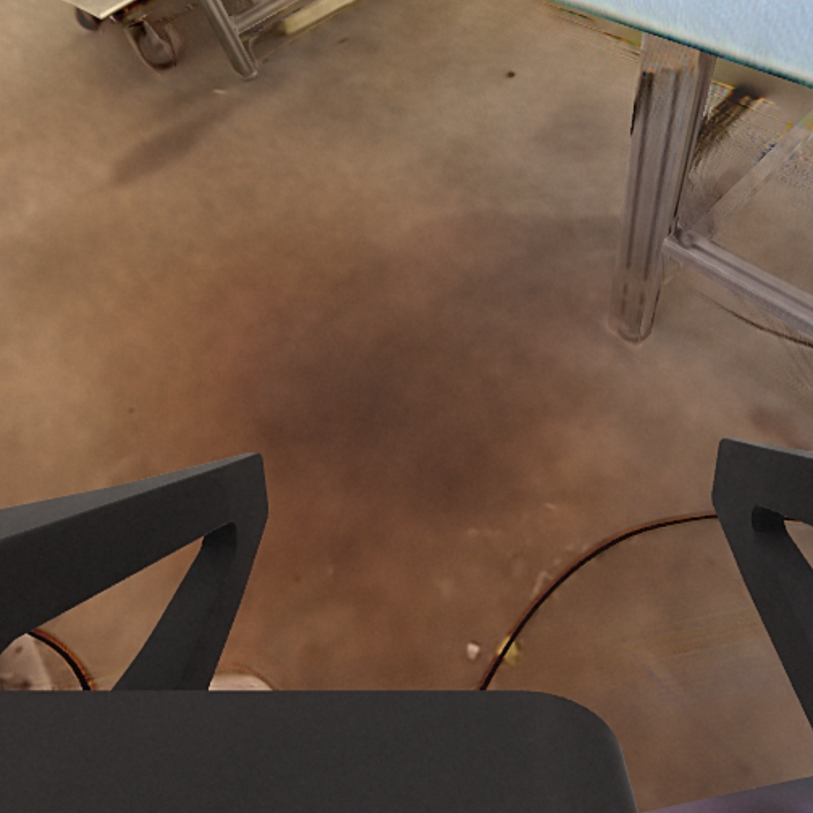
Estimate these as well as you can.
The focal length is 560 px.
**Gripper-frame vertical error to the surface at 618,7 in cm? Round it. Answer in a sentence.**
Aligning the fingers with the surface at 618,7, as seen in the wrist camera, takes a vertical move of 17 centimetres up.

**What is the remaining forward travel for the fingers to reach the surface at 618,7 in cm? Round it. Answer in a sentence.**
Only counting the approach direction, the surface at 618,7 is forward of the fingertip plane by 38 centimetres.

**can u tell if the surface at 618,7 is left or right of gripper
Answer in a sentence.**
In this image, the surface at 618,7 sits on the gripper's right.

